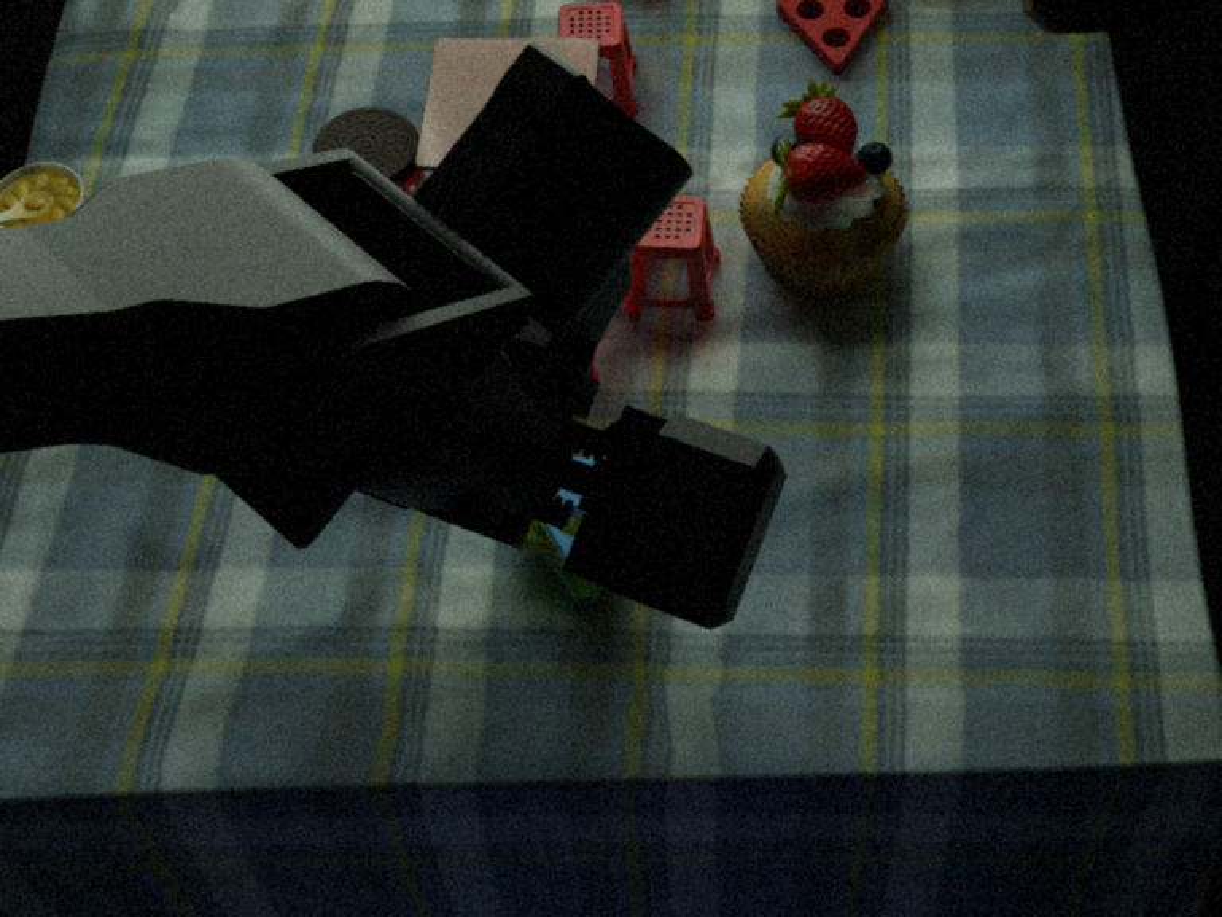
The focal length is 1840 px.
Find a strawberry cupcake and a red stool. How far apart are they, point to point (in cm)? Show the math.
Strawberry cupcake: at (797, 215), depth ≈ 74.2 cm
Red stool: at (654, 242), depth ≈ 74.6 cm
Gap in the image plane ≈ 5.9 cm
Depth gap = 74.6 − 74.2 = 0.4 cm
Total distance = √(gap in the image plane² + depth gap²) = √(5.9² + 0.4²) = 5.9 cm
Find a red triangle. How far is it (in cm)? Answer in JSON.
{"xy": [845, 31], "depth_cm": 85.3}
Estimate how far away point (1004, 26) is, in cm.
85.9
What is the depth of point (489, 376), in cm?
51.7
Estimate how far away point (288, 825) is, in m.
0.69
